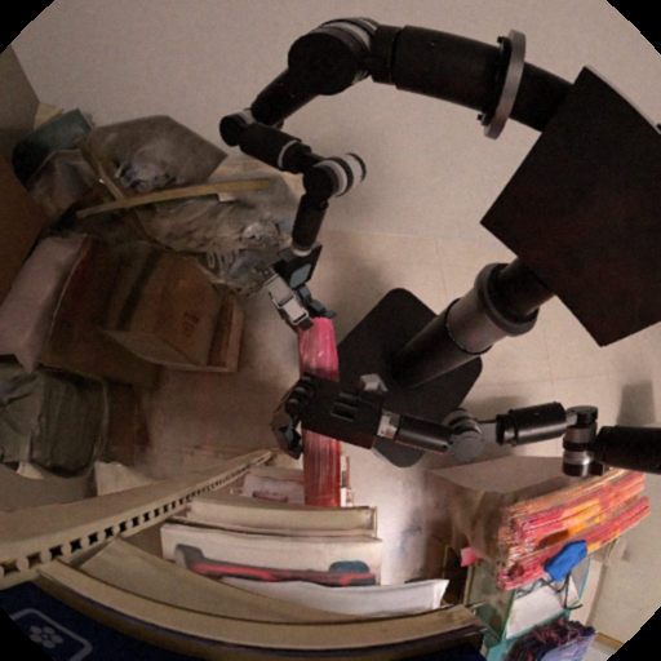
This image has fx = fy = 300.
Find the depth of the brown cardboard box at 154,296. 879 mm
In terms of depth, which comes first from the camera: the blue cloth at 567,553 or the brown carton at 220,347? The blue cloth
What's the distance from my viewpoint to the wooden lath at 152,198? 681 mm
Estimate how far the brown carton at 220,347 lies from the surface at 393,128 in the physical scene. 1276 mm
